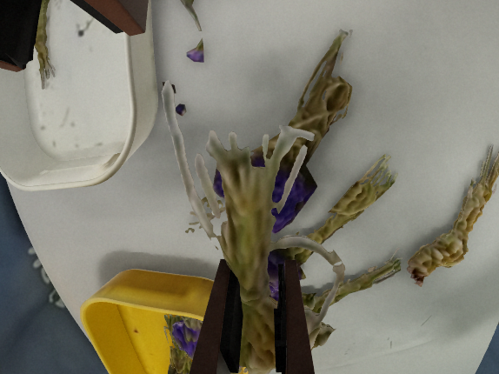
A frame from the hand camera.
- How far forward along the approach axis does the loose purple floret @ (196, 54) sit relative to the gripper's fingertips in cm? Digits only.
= 13.4
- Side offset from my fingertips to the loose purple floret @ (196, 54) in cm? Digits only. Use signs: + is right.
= -5.1
